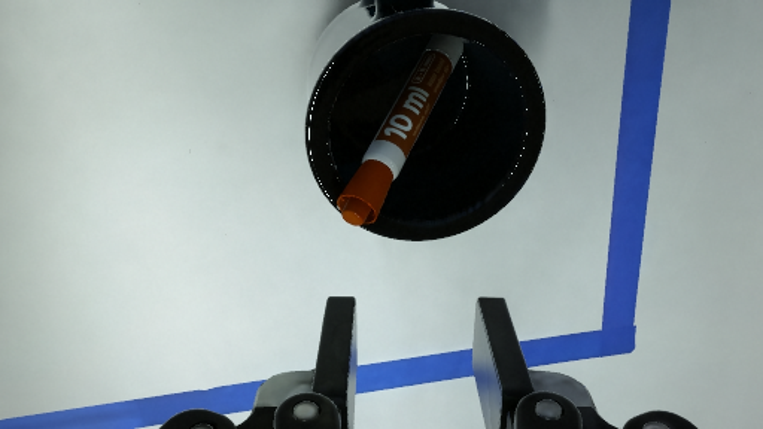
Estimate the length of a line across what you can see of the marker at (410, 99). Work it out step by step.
True span ≈ 1.6 cm
Endpoints: (399, 94), (430, 110)
Span in pixels = √((430 − 399)² + (110 − 94)²) = 35 px
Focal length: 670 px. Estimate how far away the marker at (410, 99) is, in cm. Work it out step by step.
Distance = focal length × true span / span in pixels = 670 × 1.6 / 35 = 30.6 cm
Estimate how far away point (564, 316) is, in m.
0.453
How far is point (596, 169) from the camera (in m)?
0.409
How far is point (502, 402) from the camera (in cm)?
13.4
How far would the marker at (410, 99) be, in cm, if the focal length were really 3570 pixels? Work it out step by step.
Distance = focal length × true span / span in pixels = 3570 × 1.6 / 35 = 163.2 cm
